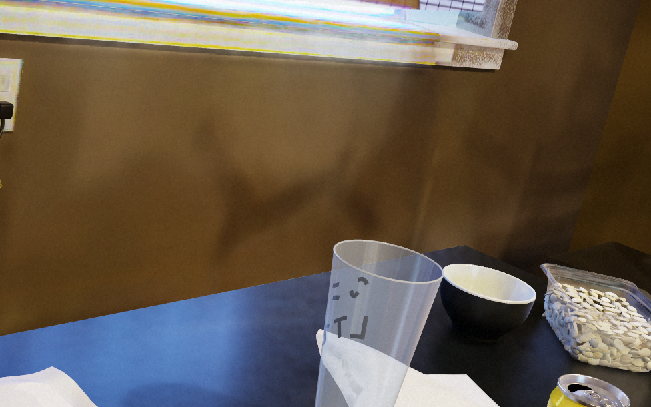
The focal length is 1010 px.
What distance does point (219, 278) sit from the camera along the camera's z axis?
2.075 metres

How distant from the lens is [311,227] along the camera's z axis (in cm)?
224.9

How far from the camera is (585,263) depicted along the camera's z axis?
2645 mm

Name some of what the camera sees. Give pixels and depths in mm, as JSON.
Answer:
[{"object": "tall cup", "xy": [361, 322], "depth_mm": 799}, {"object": "small bowl", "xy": [473, 295], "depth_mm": 1135}]

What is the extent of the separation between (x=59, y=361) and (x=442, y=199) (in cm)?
181.3

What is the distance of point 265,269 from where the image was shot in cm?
217.6

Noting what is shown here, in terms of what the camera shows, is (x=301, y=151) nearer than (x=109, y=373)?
No

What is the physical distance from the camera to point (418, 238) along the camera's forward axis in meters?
2.609

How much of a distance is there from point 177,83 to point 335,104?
1.508ft

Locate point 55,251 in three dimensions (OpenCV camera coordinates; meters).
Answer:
(-0.459, 0.082, 1.733)

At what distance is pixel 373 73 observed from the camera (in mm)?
2230

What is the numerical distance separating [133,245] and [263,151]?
344 millimetres

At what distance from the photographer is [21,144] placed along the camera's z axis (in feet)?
5.279

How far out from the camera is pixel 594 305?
124.9cm

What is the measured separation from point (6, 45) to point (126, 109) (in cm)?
26.6

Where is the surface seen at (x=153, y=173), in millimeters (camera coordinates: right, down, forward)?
(-313, -54, 1840)

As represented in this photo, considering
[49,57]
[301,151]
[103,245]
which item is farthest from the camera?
[301,151]

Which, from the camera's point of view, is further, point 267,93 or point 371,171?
point 371,171
